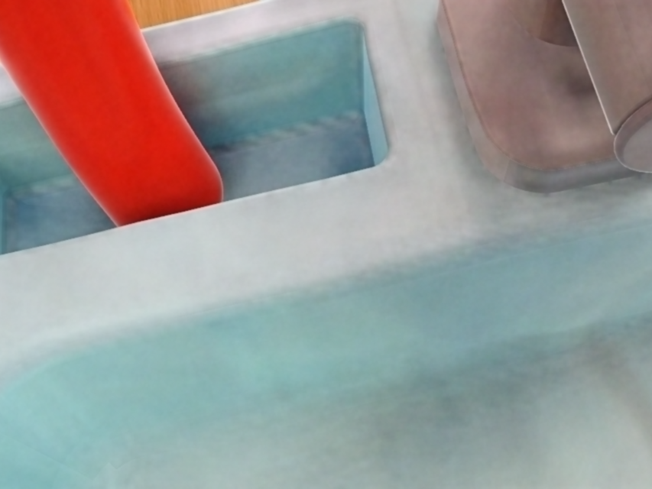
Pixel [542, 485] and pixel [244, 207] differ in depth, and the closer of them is pixel [244, 207].
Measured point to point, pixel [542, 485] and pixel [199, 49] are 123 millimetres apart.
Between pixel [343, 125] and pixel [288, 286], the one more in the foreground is pixel [288, 286].
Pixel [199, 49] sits 199 millimetres from the camera.
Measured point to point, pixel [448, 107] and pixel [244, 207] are 45 millimetres apart.
